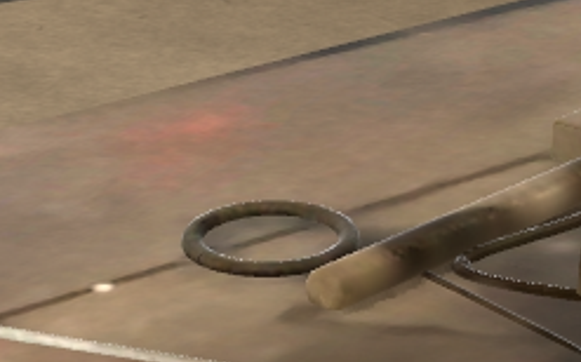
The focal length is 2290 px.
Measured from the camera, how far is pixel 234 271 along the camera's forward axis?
2.480ft

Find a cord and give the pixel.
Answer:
[546, 229]

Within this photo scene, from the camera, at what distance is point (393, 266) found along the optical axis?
2.439ft

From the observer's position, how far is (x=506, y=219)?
2.569ft

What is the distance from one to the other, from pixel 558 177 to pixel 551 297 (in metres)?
0.079

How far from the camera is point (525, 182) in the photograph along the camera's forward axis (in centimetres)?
80.2

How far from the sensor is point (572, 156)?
33.67 inches

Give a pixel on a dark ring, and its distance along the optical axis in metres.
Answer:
(339, 250), 0.768 metres

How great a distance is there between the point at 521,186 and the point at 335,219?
0.216ft

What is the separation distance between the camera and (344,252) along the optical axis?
76.9cm

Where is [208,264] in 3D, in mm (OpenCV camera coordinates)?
(-27, 28, 761)

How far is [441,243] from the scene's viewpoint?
2.493 feet

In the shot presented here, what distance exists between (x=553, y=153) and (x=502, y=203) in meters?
0.083

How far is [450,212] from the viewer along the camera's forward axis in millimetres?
776

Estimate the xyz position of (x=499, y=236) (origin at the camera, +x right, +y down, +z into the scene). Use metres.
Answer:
(0.072, 0.019, 0.782)
